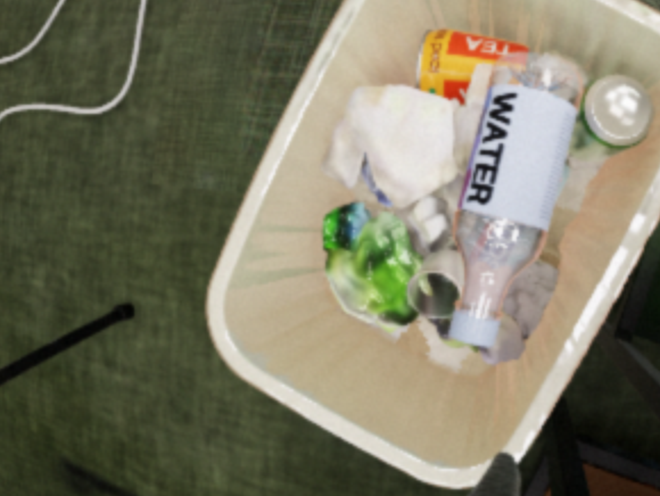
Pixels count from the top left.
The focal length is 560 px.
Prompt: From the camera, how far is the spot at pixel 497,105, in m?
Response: Roughly 0.343 m

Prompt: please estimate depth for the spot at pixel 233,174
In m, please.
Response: Roughly 0.773 m

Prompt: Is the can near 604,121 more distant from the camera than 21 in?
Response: No

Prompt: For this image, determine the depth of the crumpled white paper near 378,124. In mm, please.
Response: Roughly 366 mm

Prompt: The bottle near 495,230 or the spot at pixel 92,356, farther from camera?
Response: The spot at pixel 92,356

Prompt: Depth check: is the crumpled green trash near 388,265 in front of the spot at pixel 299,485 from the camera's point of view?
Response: Yes

